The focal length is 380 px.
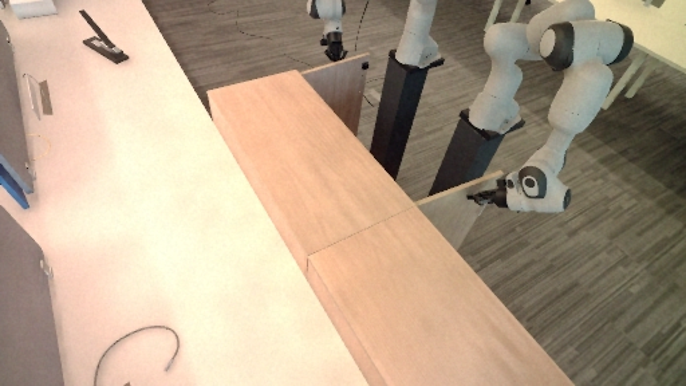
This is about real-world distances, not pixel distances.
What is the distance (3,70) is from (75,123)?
0.356 metres

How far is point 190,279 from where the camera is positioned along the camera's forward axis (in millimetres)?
1213

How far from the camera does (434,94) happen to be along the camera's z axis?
329.2 centimetres

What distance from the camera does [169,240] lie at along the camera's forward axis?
1296mm

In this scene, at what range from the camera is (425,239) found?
121.4 centimetres

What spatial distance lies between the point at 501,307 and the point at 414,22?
3.891ft

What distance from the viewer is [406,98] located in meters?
1.883

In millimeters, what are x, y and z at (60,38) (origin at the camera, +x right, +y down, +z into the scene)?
(-1486, -815, 2013)

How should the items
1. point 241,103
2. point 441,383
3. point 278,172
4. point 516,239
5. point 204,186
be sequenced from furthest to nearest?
point 516,239 > point 241,103 > point 204,186 > point 278,172 > point 441,383

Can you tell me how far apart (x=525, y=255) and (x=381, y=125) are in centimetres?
117.9

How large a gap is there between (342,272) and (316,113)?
73.1 cm

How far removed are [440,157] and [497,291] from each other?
1.054 meters

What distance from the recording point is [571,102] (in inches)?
38.33

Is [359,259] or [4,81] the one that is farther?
[4,81]

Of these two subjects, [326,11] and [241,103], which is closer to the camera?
[241,103]

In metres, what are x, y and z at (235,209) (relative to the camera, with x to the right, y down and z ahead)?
(-0.396, 0.062, 1.404)

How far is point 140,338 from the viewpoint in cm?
108.5

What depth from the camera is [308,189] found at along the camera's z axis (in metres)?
1.301

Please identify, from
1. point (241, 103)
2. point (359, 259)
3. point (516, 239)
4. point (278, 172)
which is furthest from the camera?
point (516, 239)

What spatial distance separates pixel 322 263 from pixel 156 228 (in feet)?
2.046

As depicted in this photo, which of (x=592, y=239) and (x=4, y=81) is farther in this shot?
(x=592, y=239)

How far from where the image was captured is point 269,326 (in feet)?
3.743

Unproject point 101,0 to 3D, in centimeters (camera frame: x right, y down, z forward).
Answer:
(-146.2, -116.2, 231.0)
